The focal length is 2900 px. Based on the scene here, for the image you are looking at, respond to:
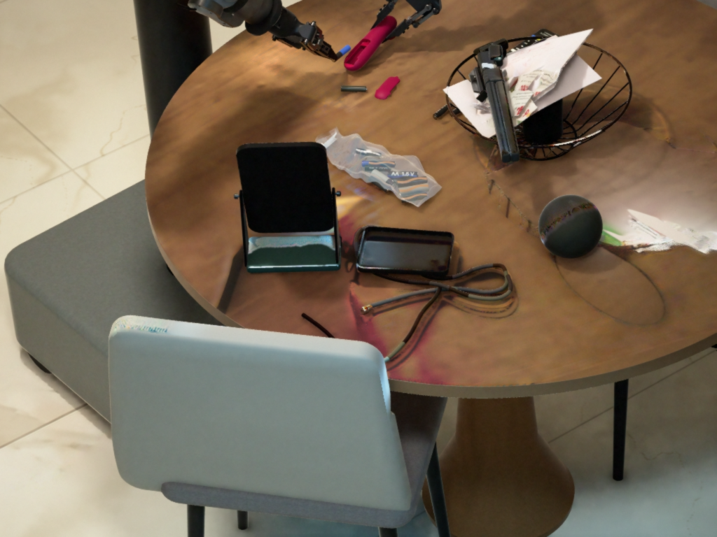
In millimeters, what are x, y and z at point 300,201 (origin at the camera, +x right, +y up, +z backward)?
(-92, 105, -4562)

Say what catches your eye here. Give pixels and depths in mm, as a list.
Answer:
- chair (206,385): 4428 mm
- black shallow rectangular tray (398,252): 4617 mm
- black framed table mirror (265,171): 4485 mm
- black wire basket (573,144): 4810 mm

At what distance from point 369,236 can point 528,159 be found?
0.328 metres

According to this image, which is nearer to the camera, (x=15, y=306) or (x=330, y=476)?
(x=330, y=476)

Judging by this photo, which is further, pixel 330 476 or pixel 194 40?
pixel 194 40

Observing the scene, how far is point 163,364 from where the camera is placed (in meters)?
4.402

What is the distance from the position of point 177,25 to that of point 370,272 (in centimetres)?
73.4

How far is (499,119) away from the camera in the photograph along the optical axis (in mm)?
4686

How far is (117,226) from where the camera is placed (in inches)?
219.81

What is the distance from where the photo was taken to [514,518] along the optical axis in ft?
17.042

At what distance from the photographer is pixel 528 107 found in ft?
15.472

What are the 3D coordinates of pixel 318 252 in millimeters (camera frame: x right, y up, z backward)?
(-64, 26, -4624)

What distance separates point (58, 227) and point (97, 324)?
0.307 m

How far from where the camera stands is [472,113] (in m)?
4.746

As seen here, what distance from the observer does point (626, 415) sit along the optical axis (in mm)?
5254

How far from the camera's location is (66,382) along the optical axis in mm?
5524

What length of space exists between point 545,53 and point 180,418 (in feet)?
2.850

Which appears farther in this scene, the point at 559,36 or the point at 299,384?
the point at 559,36
